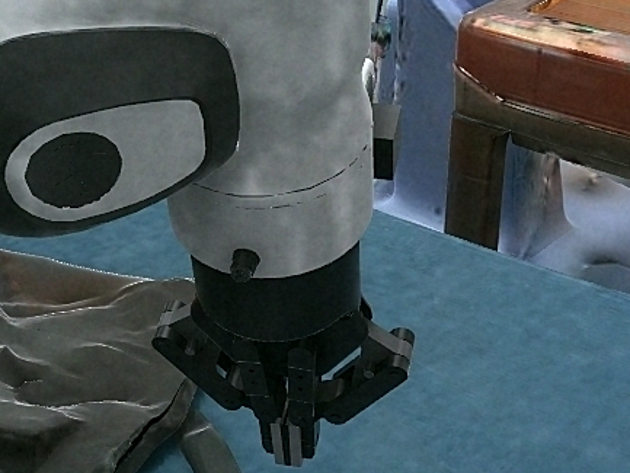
range to the spot at (89, 83) (metres): 0.423
deeper of the spot at (63, 277) and the spot at (326, 248): spot at (63, 277)
the spot at (198, 322) camera range (metres): 0.613
the spot at (77, 347) depth value (metres): 0.921
